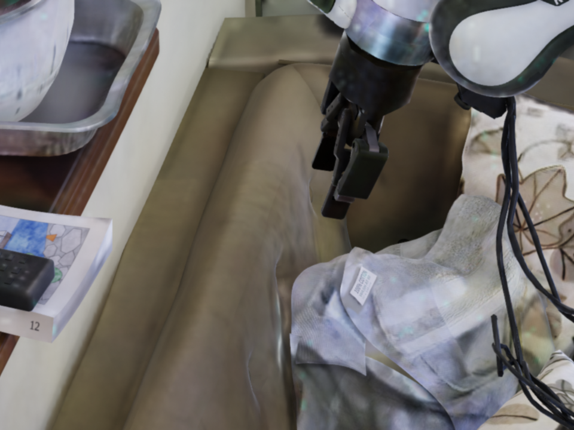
Question: Is the distance from the camera to the surface at [480, 319] smaller than the distance from the camera to the surface at [31, 55]? Return a boolean.
Answer: False

Question: What's the distance between the surface at [290, 276] and the surface at [31, 55]? Report lengths in m.
Answer: 0.69 m

Question: What distance separates the surface at [384, 386] from the camera? Report lengths in m.
Answer: 2.56 m

Question: In three-dimensional space, how far apart are the surface at [419, 14] and the surface at [225, 236]? Report lengths in m.
Answer: 0.70 m

